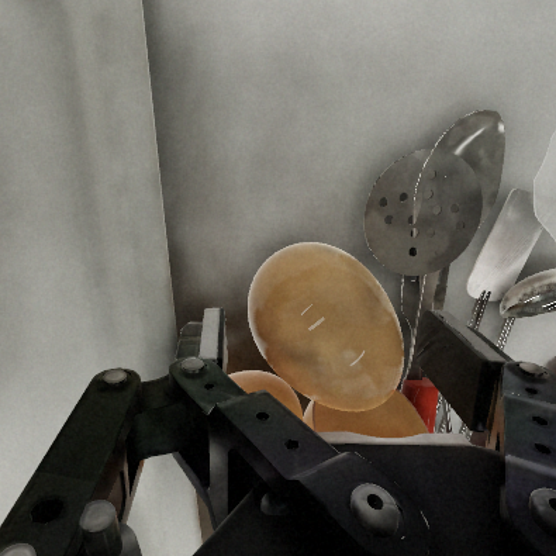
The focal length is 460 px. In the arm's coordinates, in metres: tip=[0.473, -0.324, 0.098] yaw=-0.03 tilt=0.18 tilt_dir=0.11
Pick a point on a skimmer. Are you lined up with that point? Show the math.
Skimmer: at (448, 178)
Where the gripper would land: (305, 312)
Offset right in the image ≈ 0.049 m
Offset up in the image ≈ 0.053 m
Image right, in the arm's axes = (cos(yaw), sin(yaw)) = (cos(-0.03), sin(-0.03)) = (1.000, -0.030)
Image up, in the arm's axes = (-sin(yaw), cos(yaw)) = (0.030, 1.000)
Move = offset right · image right + offset up · image up = 0.049 · (1.000, -0.030) + 0.053 · (0.030, 1.000) = (0.051, 0.052) m
Goal = tip + move = (0.473, -0.324) + (0.051, 0.052) = (0.524, -0.272) m
Length of the move = √(0.051² + 0.052²) = 0.073 m
Lined up (within 0.02 m)? 0.073 ≥ 0.02, so no
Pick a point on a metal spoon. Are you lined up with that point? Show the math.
Metal spoon: at (482, 142)
Where the gripper would land: (305, 312)
Offset right in the image ≈ 0.060 m
Offset up in the image ≈ 0.065 m
Image right, in the arm's axes = (cos(yaw), sin(yaw)) = (cos(-0.03), sin(-0.03)) = (1.000, -0.030)
Image up, in the arm's axes = (-sin(yaw), cos(yaw)) = (0.030, 1.000)
Move = offset right · image right + offset up · image up = 0.060 · (1.000, -0.030) + 0.065 · (0.030, 1.000) = (0.062, 0.063) m
Goal = tip + move = (0.473, -0.324) + (0.062, 0.063) = (0.535, -0.261) m
Length of the move = √(0.062² + 0.063²) = 0.088 m
Lined up (within 0.02 m)? 0.088 ≥ 0.02, so no
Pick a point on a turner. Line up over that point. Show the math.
Turner: at (506, 231)
Where the gripper would land: (305, 312)
Offset right in the image ≈ 0.079 m
Offset up in the image ≈ 0.030 m
Image right, in the arm's axes = (cos(yaw), sin(yaw)) = (cos(-0.03), sin(-0.03)) = (1.000, -0.030)
Image up, in the arm's axes = (-sin(yaw), cos(yaw)) = (0.030, 1.000)
Move = offset right · image right + offset up · image up = 0.079 · (1.000, -0.030) + 0.030 · (0.030, 1.000) = (0.080, 0.028) m
Goal = tip + move = (0.473, -0.324) + (0.080, 0.028) = (0.553, -0.296) m
Length of the move = √(0.080² + 0.028²) = 0.085 m
Already lined up (within 0.02 m)? 0.085 ≥ 0.02, so no
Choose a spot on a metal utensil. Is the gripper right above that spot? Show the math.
Metal utensil: at (410, 304)
Where the gripper would land: (305, 312)
Offset right in the image ≈ 0.043 m
Offset up in the image ≈ 0.002 m
Image right, in the arm's axes = (cos(yaw), sin(yaw)) = (cos(-0.03), sin(-0.03)) = (1.000, -0.030)
Image up, in the arm's axes = (-sin(yaw), cos(yaw)) = (0.030, 1.000)
Move = offset right · image right + offset up · image up = 0.043 · (1.000, -0.030) + 0.002 · (0.030, 1.000) = (0.043, 0.001) m
Goal = tip + move = (0.473, -0.324) + (0.043, 0.001) = (0.516, -0.323) m
Length of the move = √(0.043² + 0.001²) = 0.043 m
Lined up (within 0.02 m)? 0.043 ≥ 0.02, so no
